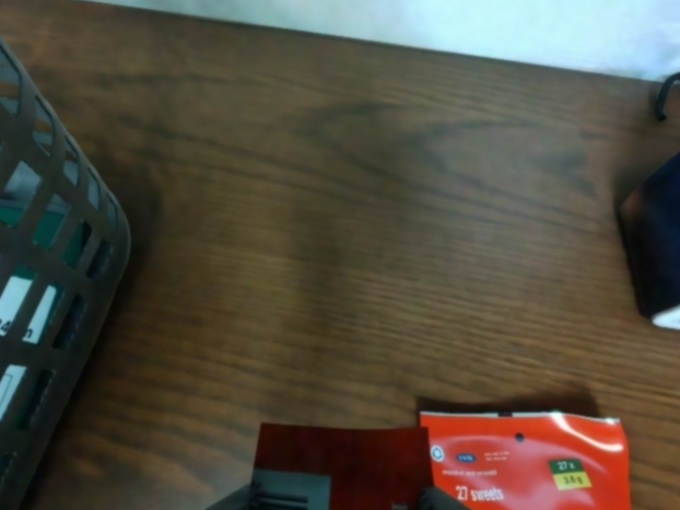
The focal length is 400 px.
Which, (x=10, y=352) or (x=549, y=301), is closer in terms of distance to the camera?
(x=10, y=352)

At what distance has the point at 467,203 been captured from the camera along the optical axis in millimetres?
291

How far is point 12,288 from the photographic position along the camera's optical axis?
0.706 ft

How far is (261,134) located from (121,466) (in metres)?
0.235

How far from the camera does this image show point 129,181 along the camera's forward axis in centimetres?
29.0

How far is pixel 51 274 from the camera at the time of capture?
0.176 m

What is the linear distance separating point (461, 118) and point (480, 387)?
0.677ft

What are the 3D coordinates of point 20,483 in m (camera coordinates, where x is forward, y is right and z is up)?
(0.195, -0.153, -0.109)

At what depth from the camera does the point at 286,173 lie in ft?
0.971

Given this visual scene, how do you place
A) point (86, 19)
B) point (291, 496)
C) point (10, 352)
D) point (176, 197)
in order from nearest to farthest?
1. point (291, 496)
2. point (10, 352)
3. point (176, 197)
4. point (86, 19)

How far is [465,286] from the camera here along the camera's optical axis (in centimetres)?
26.7

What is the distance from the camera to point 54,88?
1.048 ft

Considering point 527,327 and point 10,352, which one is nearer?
point 10,352

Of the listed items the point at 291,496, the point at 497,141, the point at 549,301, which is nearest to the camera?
the point at 291,496

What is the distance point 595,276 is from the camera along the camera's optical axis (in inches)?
10.71

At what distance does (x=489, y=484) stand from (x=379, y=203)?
0.183m

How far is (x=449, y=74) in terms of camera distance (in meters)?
0.336

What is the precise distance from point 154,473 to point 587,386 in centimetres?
25.9

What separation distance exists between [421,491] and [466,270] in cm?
21.5

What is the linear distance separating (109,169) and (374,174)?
0.639 feet

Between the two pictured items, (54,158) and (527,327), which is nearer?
(54,158)

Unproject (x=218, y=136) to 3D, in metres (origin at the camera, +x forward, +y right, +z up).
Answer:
(0.306, -0.094, 0.092)

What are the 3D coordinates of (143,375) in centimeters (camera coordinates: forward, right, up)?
(24.2, -11.7, -7.2)
